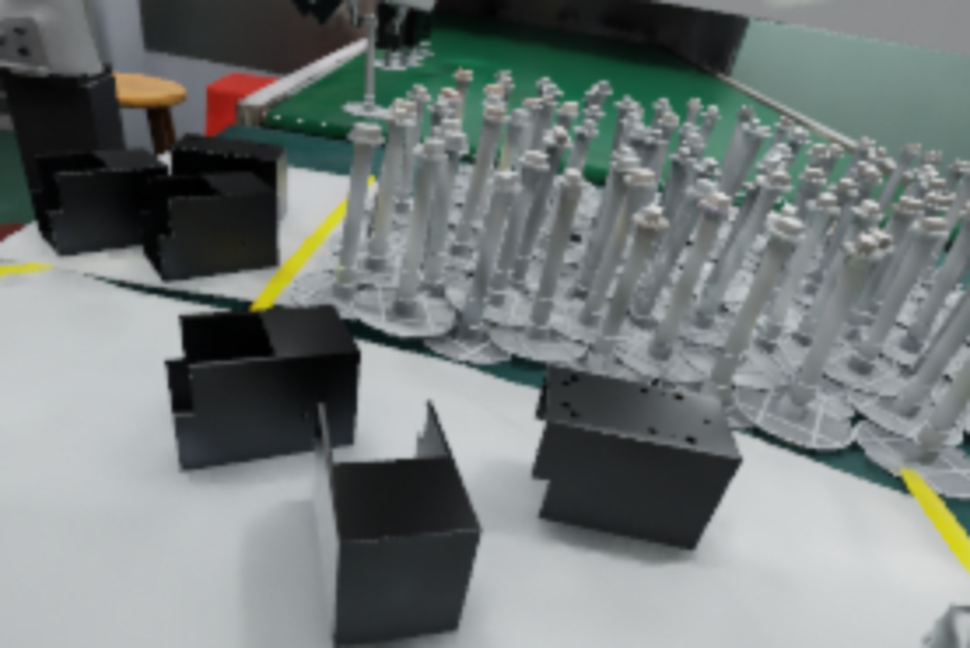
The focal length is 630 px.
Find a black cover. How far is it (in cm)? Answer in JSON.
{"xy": [404, 544], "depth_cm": 26.6}
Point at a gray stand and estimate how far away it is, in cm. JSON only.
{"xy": [428, 320], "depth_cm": 56.4}
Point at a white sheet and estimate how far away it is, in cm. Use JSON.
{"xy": [302, 208], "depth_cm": 76.5}
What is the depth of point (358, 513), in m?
0.271
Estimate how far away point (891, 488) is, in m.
0.476
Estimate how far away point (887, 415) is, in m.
0.550
